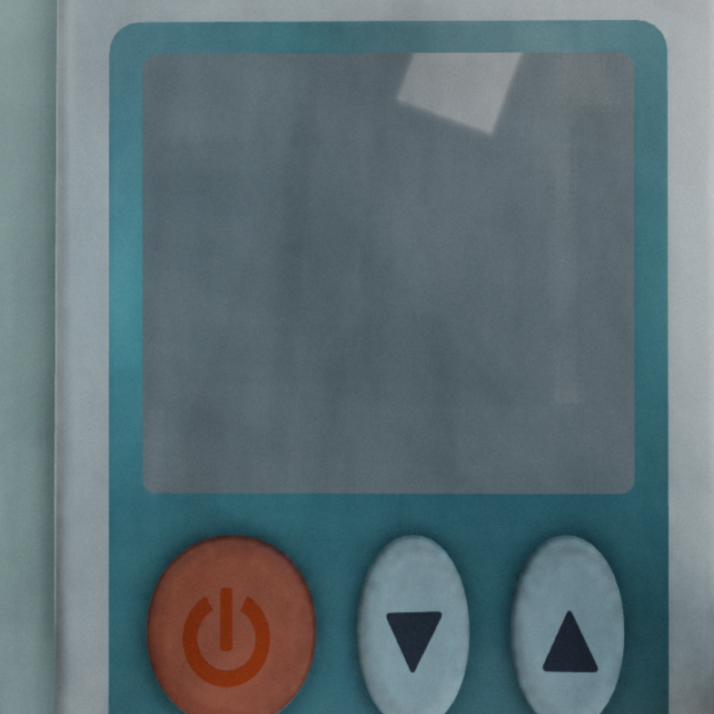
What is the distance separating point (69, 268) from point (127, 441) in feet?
0.050

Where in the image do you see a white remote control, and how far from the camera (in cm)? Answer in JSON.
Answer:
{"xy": [470, 569], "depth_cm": 7.3}

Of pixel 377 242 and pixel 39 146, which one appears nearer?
pixel 377 242

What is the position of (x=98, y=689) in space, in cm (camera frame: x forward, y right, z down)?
(7.3, -2.2, 2.8)

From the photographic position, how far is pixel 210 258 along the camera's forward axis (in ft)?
0.241

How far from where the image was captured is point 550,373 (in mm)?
73

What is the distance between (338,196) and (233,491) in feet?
0.086

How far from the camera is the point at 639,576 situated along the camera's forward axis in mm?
73

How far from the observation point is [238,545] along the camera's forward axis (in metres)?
0.072

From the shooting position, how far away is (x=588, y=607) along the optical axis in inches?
2.82

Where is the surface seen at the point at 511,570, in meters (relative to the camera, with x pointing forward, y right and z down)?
(0.073, 0.013, 0.018)

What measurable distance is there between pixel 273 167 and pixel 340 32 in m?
0.013

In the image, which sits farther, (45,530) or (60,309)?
(45,530)

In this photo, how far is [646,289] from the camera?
73 millimetres

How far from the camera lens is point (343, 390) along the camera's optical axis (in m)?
0.073

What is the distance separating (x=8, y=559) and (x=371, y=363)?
0.049 meters

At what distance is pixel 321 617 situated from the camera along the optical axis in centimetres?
7.3

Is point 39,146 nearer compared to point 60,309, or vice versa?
point 60,309
